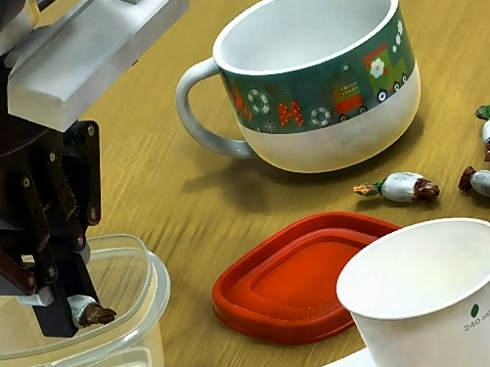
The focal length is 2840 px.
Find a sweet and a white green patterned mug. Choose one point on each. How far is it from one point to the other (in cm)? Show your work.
Sweet: at (404, 181), depth ≈ 171.4 cm
White green patterned mug: at (353, 102), depth ≈ 173.1 cm
Offset in the image plane ≈ 5.7 cm
Depth offset = 173.1 − 171.4 = 1.7 cm
Total distance = √(offset in the image plane² + depth offset²) = √(5.7² + 1.7²) = 5.9 cm
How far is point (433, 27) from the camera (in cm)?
191.0
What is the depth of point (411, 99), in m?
1.760
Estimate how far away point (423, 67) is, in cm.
186.6
